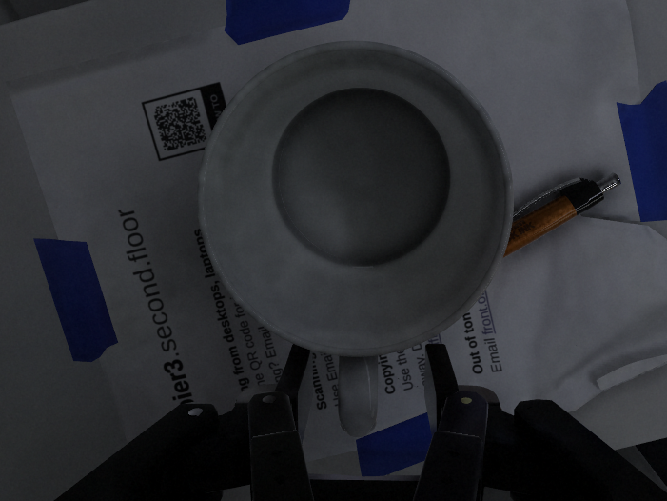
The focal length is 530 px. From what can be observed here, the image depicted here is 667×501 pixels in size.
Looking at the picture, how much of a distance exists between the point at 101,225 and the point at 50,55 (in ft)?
0.261

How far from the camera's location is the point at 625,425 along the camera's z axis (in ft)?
0.867

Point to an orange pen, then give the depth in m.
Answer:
[537,223], 0.232 m

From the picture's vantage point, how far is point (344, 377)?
176 millimetres

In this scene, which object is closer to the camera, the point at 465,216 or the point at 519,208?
the point at 465,216

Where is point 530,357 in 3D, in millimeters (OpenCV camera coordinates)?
(95, 51, 252)

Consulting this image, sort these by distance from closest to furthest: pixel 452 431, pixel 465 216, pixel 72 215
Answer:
pixel 452 431
pixel 465 216
pixel 72 215

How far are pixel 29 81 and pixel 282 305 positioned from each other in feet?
0.562

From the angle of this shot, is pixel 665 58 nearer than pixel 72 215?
Yes

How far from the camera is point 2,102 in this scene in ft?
0.823

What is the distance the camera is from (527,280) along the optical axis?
9.75 inches

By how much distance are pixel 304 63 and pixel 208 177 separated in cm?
4.3

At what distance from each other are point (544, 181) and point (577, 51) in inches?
2.35

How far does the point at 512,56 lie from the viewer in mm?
228

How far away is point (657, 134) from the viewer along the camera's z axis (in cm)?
23.1

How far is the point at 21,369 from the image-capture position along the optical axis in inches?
11.02

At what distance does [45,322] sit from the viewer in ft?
0.897

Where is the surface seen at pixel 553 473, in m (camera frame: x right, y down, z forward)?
(0.061, 0.062, 0.148)
